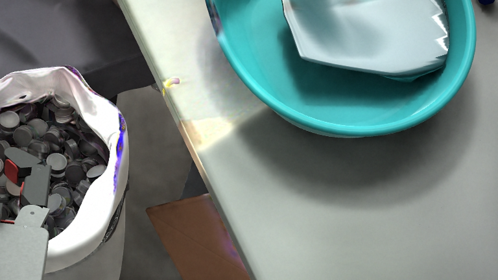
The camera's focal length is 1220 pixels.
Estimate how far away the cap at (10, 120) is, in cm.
194.1
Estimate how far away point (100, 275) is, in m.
2.03
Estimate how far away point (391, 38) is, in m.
1.81
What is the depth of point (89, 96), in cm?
190.8
